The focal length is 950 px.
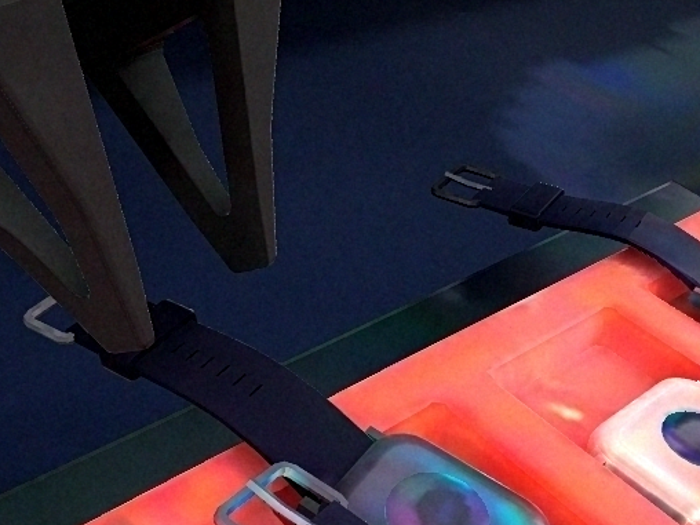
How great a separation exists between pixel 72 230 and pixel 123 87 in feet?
0.20

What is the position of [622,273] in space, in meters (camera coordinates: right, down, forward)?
(0.082, 0.003, 0.289)

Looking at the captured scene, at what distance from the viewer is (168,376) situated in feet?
0.71

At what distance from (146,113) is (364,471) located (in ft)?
0.33

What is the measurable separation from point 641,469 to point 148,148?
140mm

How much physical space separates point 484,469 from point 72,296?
4.01 inches

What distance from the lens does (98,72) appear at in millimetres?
234

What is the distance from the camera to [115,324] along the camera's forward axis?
0.20 m

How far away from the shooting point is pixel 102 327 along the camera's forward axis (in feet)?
0.65

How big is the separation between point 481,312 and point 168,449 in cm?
12.0

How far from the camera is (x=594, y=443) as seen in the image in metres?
0.23

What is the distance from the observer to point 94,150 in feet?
0.57

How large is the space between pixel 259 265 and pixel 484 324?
68 millimetres

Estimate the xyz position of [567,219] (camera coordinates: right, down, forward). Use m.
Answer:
(0.069, -0.014, 0.302)

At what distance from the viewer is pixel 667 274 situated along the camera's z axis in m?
0.29

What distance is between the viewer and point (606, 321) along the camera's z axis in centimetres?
27.5

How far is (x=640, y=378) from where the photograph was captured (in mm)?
269

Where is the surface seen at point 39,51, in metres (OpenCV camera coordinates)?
(-0.053, -0.036, 0.161)
